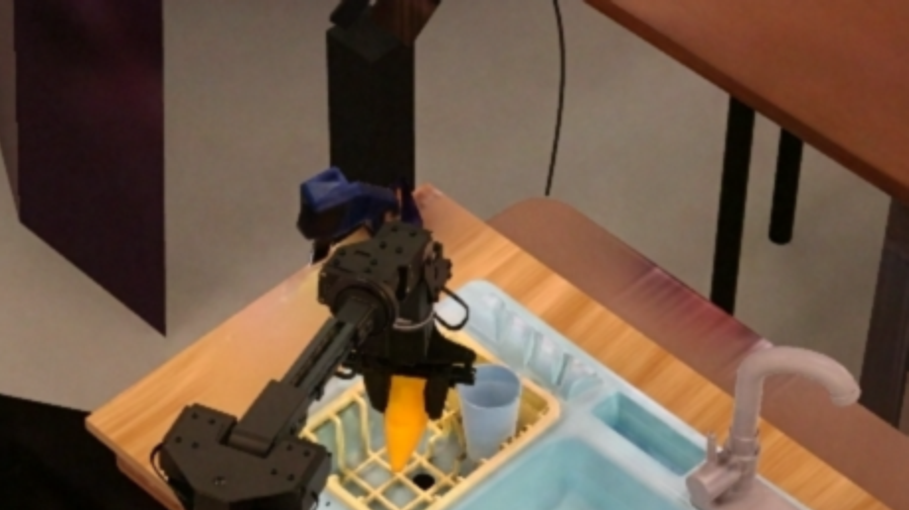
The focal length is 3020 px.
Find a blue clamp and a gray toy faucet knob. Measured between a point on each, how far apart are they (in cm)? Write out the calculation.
Blue clamp: at (338, 210), depth ≈ 251.1 cm
Gray toy faucet knob: at (700, 487), depth ≈ 221.1 cm
Offset across the image ≈ 34.3 cm
Depth offset = 251.1 − 221.1 = 30.0 cm
Distance = √(offset across the image² + depth offset²) = √(34.3² + 30.0²) = 45.6 cm
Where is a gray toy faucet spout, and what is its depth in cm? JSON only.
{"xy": [813, 364], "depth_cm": 214.2}
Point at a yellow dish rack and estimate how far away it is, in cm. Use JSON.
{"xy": [532, 400], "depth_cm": 234.0}
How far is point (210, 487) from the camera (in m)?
1.902
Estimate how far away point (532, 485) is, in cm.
231.8
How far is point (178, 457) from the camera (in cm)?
192.0
